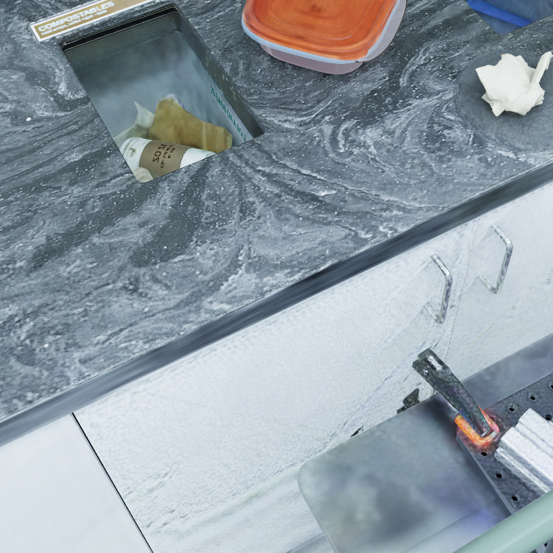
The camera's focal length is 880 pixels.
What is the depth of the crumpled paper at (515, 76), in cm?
95.7
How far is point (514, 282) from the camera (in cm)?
113.7
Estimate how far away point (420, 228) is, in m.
0.87
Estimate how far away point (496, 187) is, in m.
0.89
